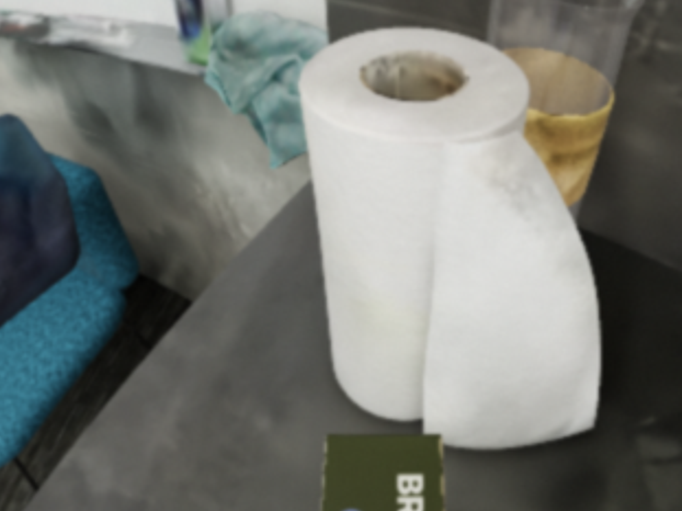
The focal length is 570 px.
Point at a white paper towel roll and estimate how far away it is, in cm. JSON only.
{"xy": [398, 132], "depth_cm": 18.1}
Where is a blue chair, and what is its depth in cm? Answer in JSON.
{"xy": [3, 268], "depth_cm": 61.7}
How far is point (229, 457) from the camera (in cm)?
33.2
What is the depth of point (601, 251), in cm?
43.0
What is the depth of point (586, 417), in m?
0.320
